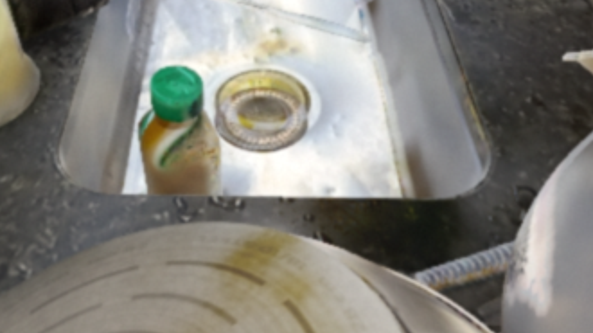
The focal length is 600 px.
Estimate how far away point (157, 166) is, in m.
0.412
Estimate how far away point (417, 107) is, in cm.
54.4
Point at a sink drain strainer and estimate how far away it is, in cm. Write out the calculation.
Position in the image: (261, 121)
Opposite edges: (217, 117), (306, 117)
Span in the image = 306 - 217 = 89 px
Actual span ≈ 8.8 cm
Depth = focal length * actual span / span in the image = 600 * 8.8 / 89 = 59.3 cm
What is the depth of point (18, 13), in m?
0.469
